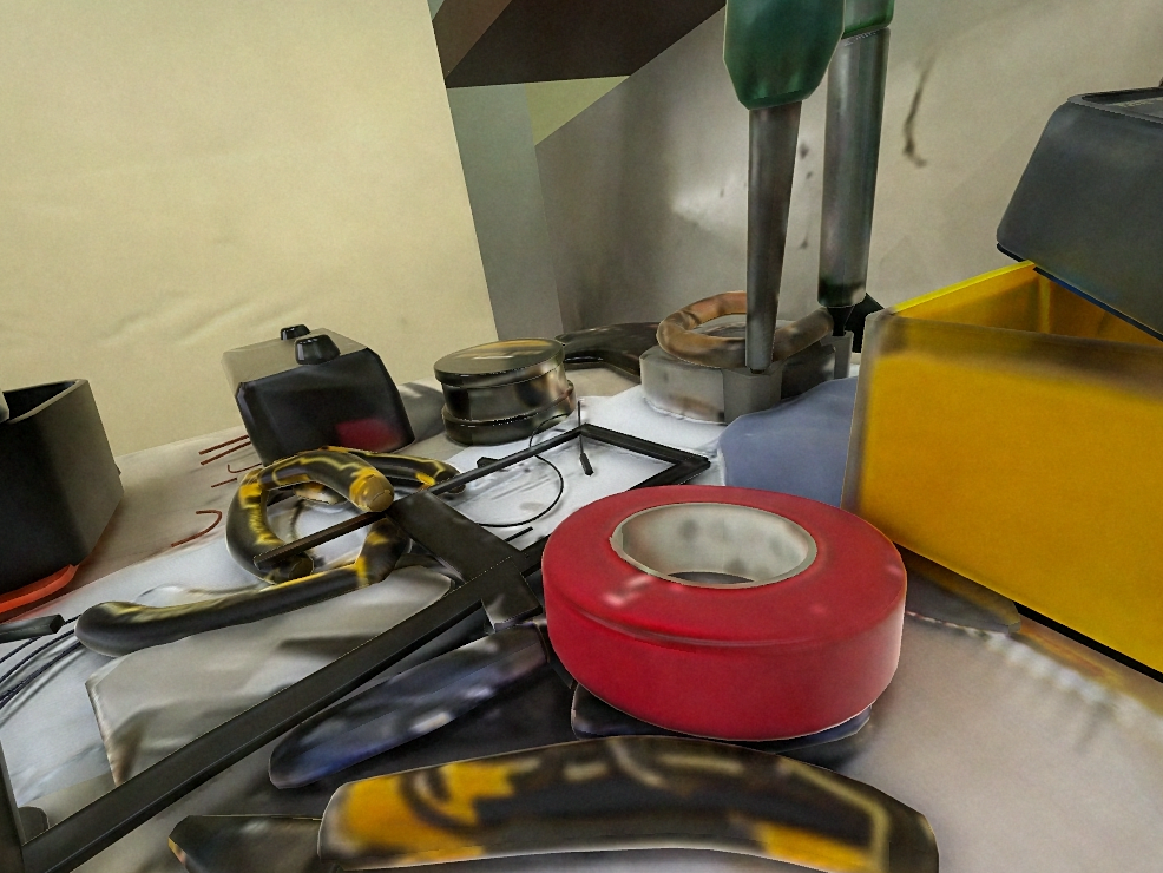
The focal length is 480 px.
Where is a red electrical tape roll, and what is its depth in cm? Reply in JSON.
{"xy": [616, 562], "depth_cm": 9.8}
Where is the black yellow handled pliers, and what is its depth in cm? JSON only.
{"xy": [356, 485], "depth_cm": 16.2}
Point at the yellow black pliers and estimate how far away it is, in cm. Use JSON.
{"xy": [691, 807], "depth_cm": 7.2}
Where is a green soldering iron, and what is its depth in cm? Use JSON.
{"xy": [768, 28], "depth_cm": 11.5}
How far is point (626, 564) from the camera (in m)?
0.096
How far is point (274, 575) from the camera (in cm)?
14.5
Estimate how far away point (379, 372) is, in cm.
23.6
